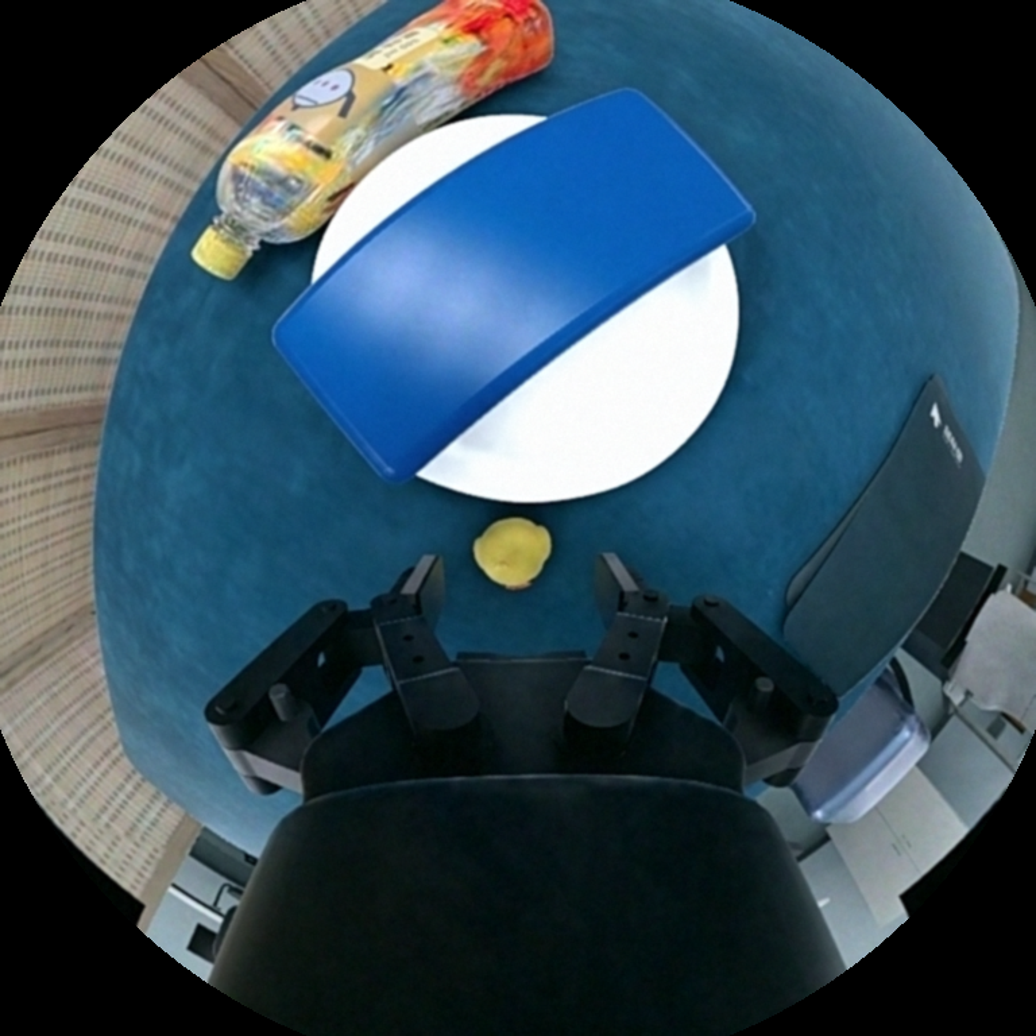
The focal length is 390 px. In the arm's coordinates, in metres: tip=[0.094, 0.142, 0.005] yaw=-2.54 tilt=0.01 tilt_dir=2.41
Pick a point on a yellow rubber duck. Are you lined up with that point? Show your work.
Yellow rubber duck: at (520, 548)
Going straight down, the gripper lands at: (519, 566)
Gap right in the picture ≈ 0.001 m
Gap up in the picture ≈ 0.008 m
Picture right, in the arm's axes = (cos(yaw), sin(yaw)) = (cos(-2.54), sin(-2.54)) = (-0.824, -0.566)
Picture up, in the arm's axes = (-sin(yaw), cos(yaw)) = (0.566, -0.824)
Move = gap right × picture right + gap up × picture up = 0.001 × (-0.824, -0.566) + 0.008 × (0.566, -0.824) = (0.004, -0.007) m
Goal = tip + move = (0.094, 0.142) + (0.004, -0.007) = (0.098, 0.135) m
Length of the move = √(0.004² + (-0.007)²) = 0.008 m
Lined up (within 0.02 m)? 0.008 < 0.02, so yes
